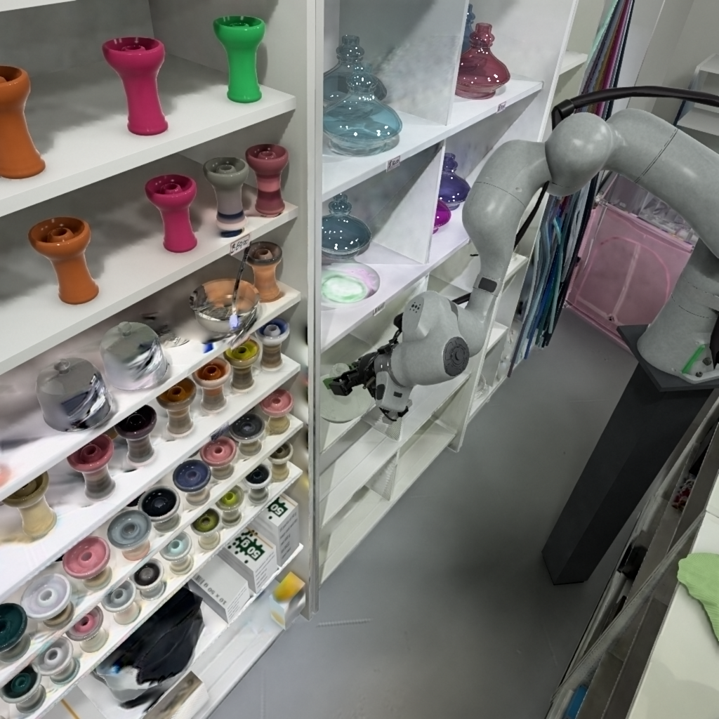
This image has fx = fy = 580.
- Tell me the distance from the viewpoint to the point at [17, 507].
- Roughly 71.9 cm.
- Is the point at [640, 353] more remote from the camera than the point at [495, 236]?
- yes
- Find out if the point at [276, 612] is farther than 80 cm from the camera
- yes
